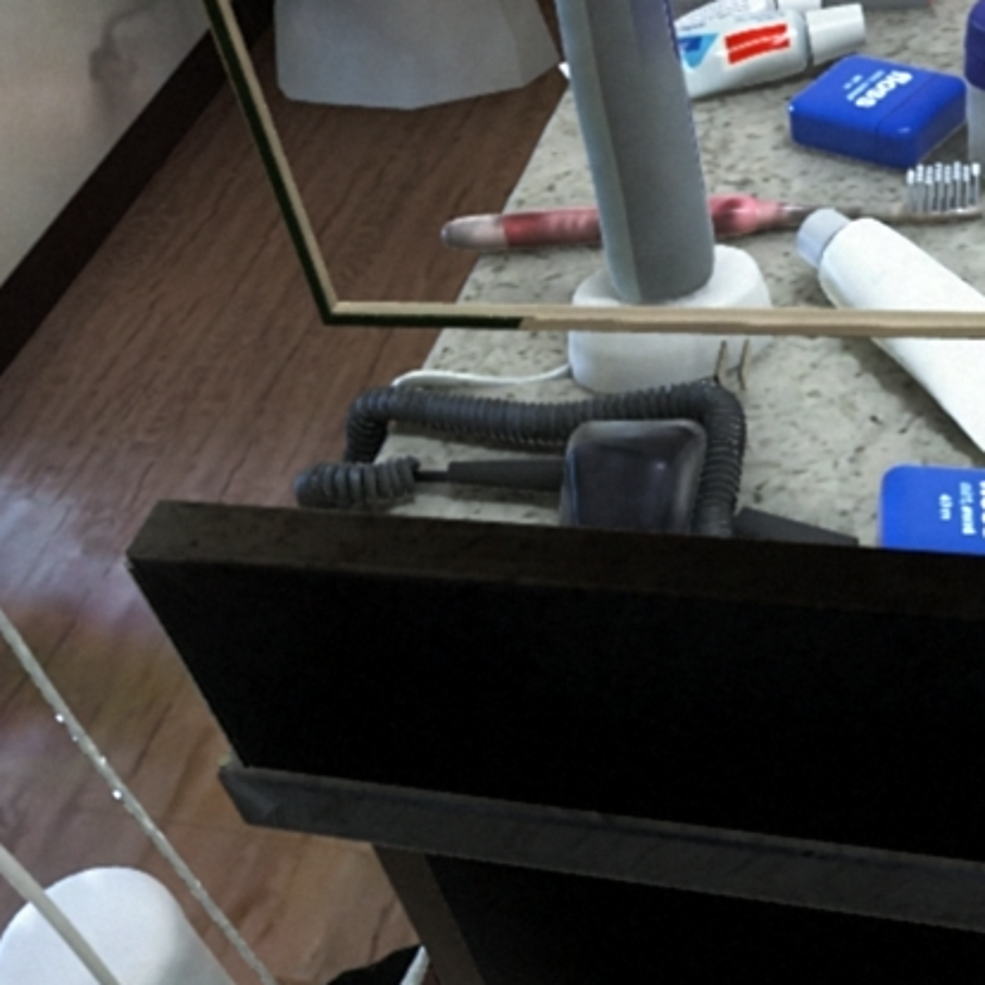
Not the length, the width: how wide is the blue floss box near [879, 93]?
Just about 56 millimeters.
